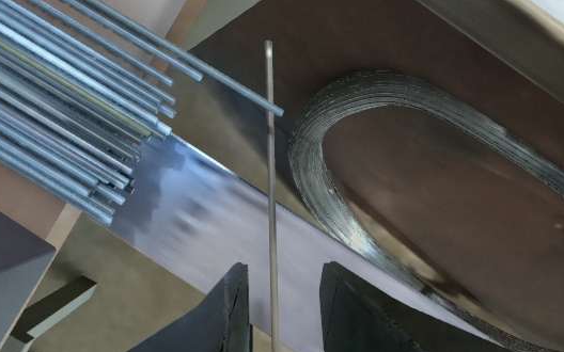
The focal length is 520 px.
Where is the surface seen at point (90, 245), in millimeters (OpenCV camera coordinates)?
(-435, 159, 1162)

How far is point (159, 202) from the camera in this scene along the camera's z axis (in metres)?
0.15

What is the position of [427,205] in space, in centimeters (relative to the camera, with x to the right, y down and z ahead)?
(25.6, 5.2, 92.9)

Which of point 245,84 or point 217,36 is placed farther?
point 245,84

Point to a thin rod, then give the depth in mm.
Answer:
[10,99], 121 mm

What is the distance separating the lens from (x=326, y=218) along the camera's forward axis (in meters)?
1.10

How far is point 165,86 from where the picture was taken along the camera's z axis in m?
1.17

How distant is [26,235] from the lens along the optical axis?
0.418 ft

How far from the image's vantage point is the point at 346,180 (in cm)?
116.3

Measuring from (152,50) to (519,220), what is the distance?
0.70 m

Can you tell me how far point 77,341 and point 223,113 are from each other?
0.62 m

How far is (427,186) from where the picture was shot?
85.6 cm

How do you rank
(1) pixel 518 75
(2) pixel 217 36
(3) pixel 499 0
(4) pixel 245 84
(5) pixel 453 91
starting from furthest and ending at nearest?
(4) pixel 245 84 → (2) pixel 217 36 → (5) pixel 453 91 → (1) pixel 518 75 → (3) pixel 499 0

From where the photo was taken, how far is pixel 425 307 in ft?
0.51

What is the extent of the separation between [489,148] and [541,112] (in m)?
0.12

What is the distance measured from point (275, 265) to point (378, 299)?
7.0 cm

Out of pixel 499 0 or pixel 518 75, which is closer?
pixel 499 0

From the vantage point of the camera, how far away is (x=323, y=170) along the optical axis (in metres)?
1.02
